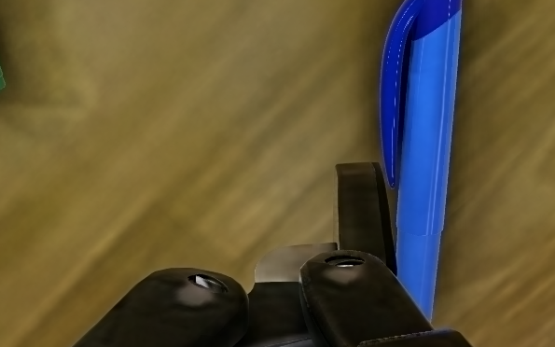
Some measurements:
Tell me the distance from the viewpoint to the surface at (53, 234). (in cm) Leave out the unit.
Answer: 26.4
The surface at (171, 281) — depth in cm? Leave out the unit.
Answer: 12.1
How much is the distance from the surface at (194, 56) to the surface at (36, 306) in cm? Leave out the unit.
Answer: 8.3
